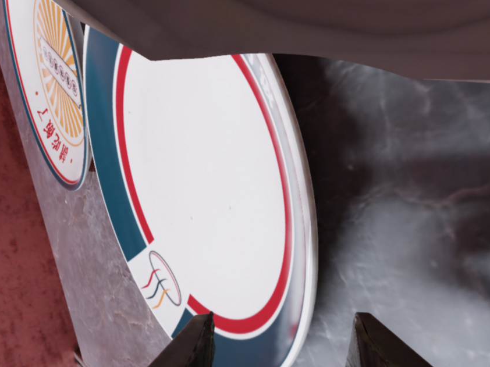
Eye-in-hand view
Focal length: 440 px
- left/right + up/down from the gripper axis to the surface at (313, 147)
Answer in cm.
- 1.2 centimeters right and 3.0 centimeters up
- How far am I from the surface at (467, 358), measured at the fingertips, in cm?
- About 4.9 centimeters
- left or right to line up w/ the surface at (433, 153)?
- Right
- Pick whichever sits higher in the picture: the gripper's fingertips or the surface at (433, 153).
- The surface at (433, 153)
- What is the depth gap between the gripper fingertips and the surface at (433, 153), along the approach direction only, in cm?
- About 1.9 centimeters
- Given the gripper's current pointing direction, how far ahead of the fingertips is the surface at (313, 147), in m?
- About 0.050 meters
